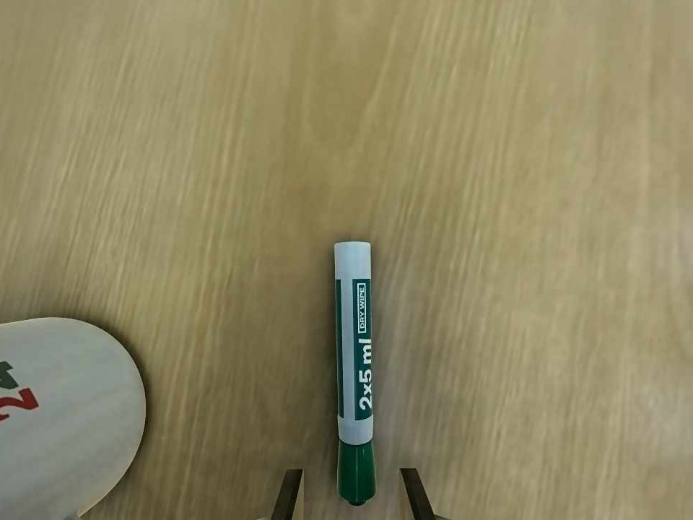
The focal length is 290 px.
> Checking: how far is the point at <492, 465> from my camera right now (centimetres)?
About 14.6 cm.
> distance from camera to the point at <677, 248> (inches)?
Somewhere near 6.0 in.
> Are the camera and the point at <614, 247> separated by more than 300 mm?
No.
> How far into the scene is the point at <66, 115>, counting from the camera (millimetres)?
Estimated at 165 mm.
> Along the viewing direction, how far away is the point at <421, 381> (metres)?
It's about 0.149 m away.
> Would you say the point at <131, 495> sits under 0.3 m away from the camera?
Yes.
